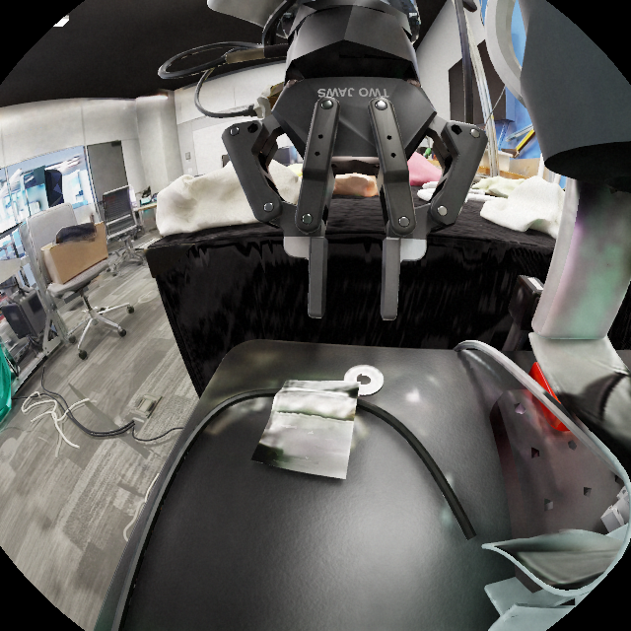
How far back from the lens is the white towel @ (539, 202), in millimetres? 242
How far back from the lens is the grey chair @ (81, 284), in millimetres? 1292
How far back from the lens is the washer @ (369, 387), in millimetres? 132
How far back from the lens is the point at (276, 414), in millimetres? 120
